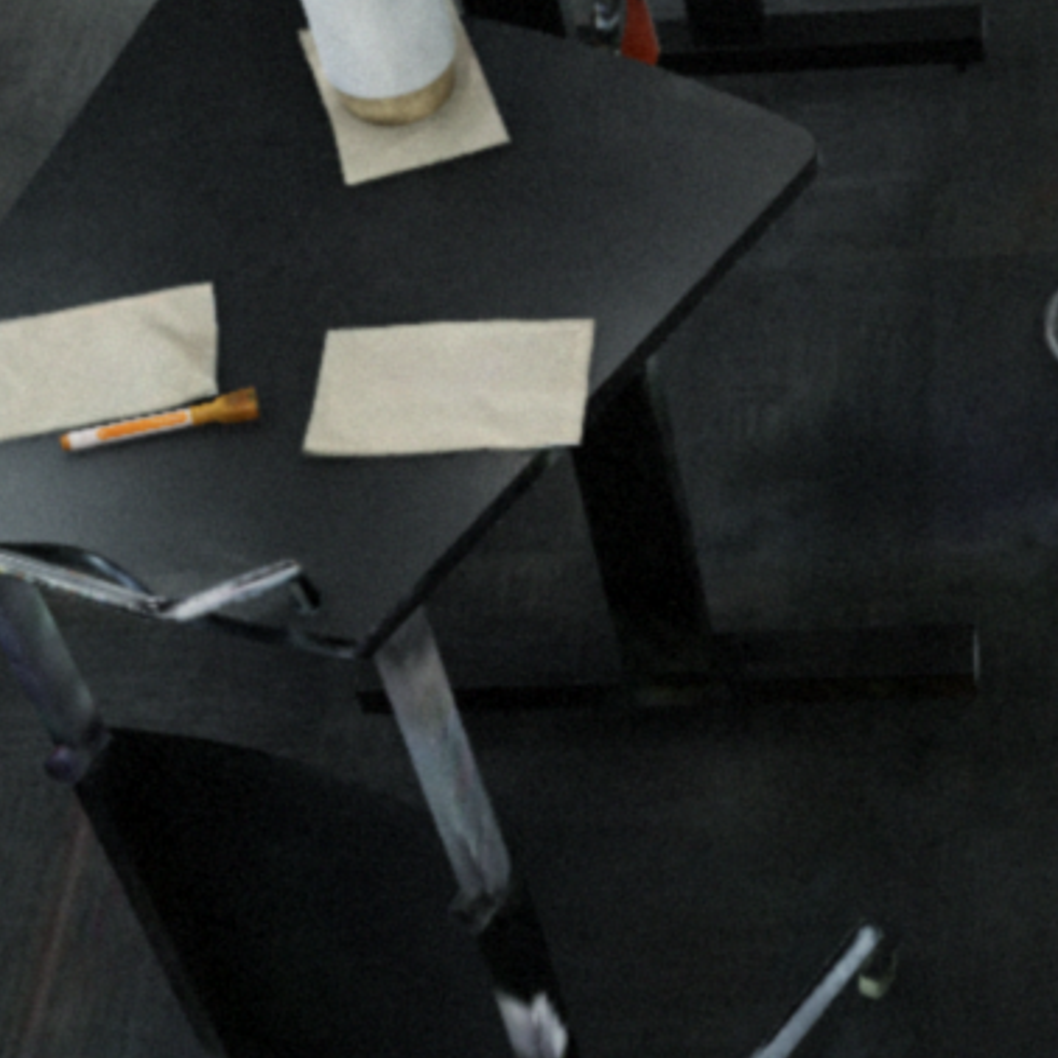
* **length (the beige rectangle at pixel column 370, row 368):** 0.16m
* **distance camera to the beige rectangle at pixel column 370, row 368:** 1.70m
* **depth reading for the white mug at pixel column 382, row 37:** 1.77m
* **the white mug at pixel column 382, row 37 to the beige rectangle at pixel column 370, row 368 straight line:** 0.23m
